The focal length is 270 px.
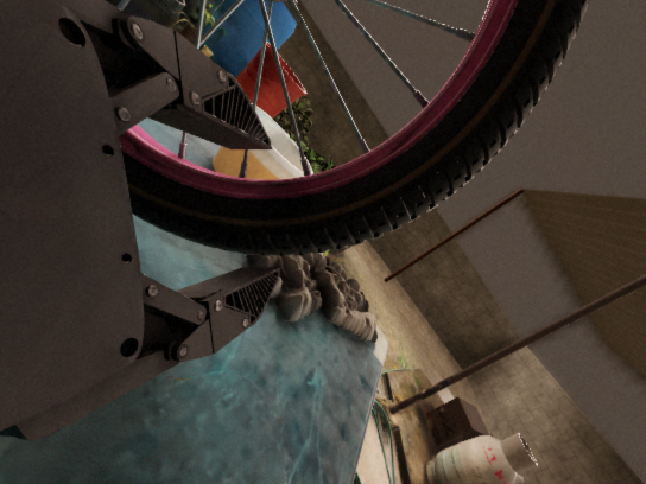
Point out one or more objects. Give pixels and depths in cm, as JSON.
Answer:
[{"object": "pink rimmed bicycle wheel", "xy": [320, 210], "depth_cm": 17.8}]

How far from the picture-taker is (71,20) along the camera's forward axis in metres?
0.069

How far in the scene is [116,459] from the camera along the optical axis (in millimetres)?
144

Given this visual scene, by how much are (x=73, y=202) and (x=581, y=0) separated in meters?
0.227

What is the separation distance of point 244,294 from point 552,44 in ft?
0.684

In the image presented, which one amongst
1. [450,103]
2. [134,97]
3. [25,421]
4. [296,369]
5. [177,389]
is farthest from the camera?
[296,369]

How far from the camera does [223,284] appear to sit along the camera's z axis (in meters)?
0.151

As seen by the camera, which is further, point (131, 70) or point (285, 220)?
point (285, 220)

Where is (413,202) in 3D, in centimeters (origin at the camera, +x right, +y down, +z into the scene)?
(5.9, -2.4, 16.2)

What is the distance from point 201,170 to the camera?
8.24 inches

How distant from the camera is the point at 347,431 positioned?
0.254m

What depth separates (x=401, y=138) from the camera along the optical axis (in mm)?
167

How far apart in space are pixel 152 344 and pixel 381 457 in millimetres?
1768

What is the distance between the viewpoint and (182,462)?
158mm

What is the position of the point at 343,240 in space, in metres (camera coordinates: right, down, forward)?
(0.018, 0.000, 0.181)

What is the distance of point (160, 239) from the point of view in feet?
0.850

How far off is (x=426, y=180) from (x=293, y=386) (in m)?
0.210

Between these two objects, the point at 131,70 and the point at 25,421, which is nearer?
the point at 25,421
